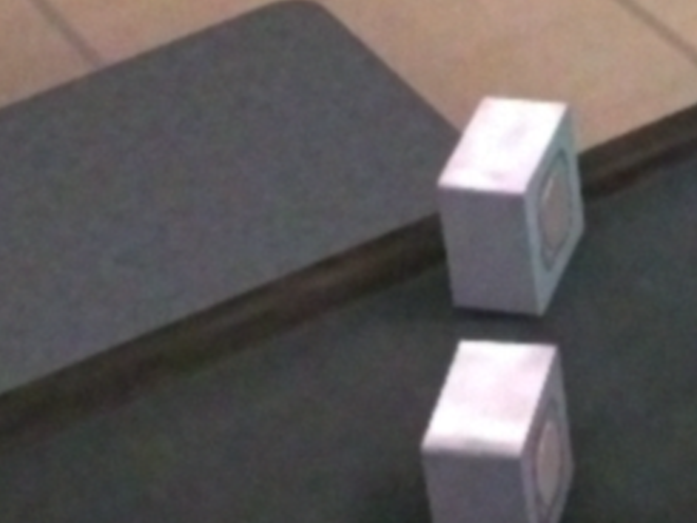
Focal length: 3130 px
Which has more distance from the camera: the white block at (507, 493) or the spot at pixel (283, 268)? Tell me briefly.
The spot at pixel (283, 268), I'd say.
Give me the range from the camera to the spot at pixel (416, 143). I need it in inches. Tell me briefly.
85 inches or so.
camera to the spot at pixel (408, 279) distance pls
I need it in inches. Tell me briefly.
About 30 inches.
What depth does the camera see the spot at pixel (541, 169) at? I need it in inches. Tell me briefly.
Somewhere near 28 inches.
